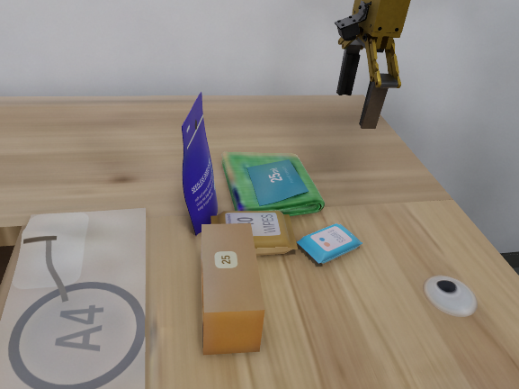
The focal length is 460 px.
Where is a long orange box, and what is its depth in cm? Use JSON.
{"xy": [229, 246], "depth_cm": 60.7}
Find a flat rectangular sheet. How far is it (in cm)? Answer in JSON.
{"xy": [90, 275], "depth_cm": 64.5}
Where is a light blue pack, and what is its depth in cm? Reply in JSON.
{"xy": [317, 246], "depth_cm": 70.1}
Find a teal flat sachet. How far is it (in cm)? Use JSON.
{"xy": [276, 182], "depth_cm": 81.4}
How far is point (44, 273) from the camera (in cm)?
64.3
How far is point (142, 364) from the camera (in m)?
0.54
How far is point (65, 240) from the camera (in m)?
0.69
